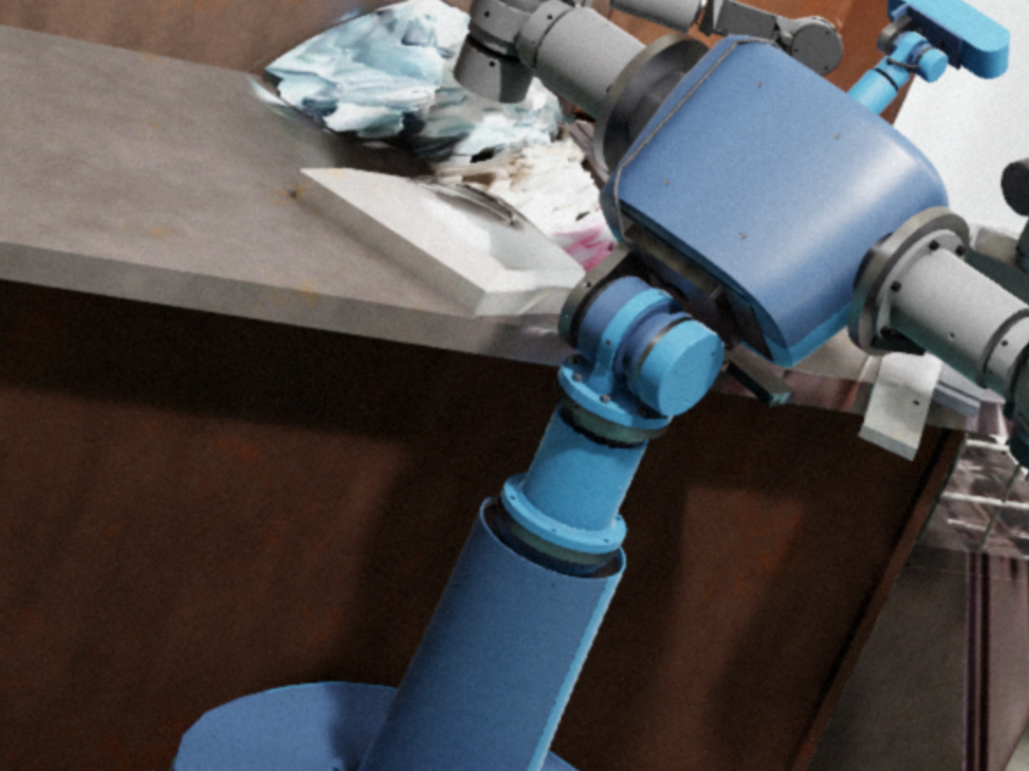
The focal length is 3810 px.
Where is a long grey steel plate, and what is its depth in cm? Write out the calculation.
Pixel: (905, 388)
Edge pixels: (871, 391), (927, 408)
Span in pixels = sqrt((927 - 871)^2 + (408 - 391)^2) = 59 px
True span: about 7.0 cm
Distance = focal length * true span / span in pixels = 3810 * 7.0 / 59 = 452.0 cm
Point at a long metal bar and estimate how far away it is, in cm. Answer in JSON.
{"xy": [758, 381], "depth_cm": 418.6}
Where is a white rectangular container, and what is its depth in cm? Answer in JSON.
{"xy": [475, 260], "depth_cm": 408.3}
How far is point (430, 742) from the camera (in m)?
3.941
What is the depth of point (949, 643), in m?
4.814
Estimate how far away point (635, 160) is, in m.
3.862
